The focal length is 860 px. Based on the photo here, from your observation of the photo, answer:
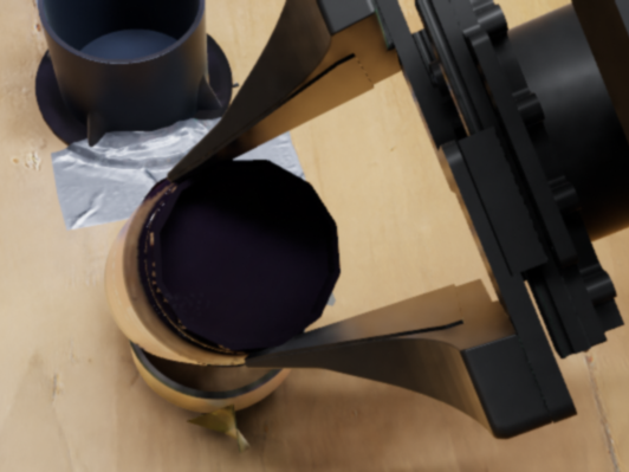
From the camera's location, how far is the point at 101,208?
44.2cm

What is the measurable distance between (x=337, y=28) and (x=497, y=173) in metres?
0.043

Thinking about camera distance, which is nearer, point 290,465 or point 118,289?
point 118,289

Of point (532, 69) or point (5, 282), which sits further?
point (5, 282)

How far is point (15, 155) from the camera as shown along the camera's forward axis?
45.2cm

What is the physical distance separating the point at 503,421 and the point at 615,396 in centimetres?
27.3

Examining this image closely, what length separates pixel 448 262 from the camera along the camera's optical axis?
0.446m

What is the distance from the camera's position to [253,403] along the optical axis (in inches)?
15.73

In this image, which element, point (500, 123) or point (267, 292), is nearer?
point (500, 123)

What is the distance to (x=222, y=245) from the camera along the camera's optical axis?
0.897ft

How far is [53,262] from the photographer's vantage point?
0.425 metres

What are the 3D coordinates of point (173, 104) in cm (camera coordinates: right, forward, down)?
(-7.3, 44.6, -6.7)

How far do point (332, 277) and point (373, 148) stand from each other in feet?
0.695

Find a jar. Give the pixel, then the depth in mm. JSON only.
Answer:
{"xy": [235, 298], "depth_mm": 273}

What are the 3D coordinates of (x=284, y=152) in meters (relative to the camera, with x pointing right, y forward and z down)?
(-0.016, 0.469, -0.046)

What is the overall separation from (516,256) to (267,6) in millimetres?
382

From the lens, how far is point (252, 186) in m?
0.279

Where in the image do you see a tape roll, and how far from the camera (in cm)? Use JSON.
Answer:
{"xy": [208, 401], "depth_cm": 38.0}

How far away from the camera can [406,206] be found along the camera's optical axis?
46.0 centimetres
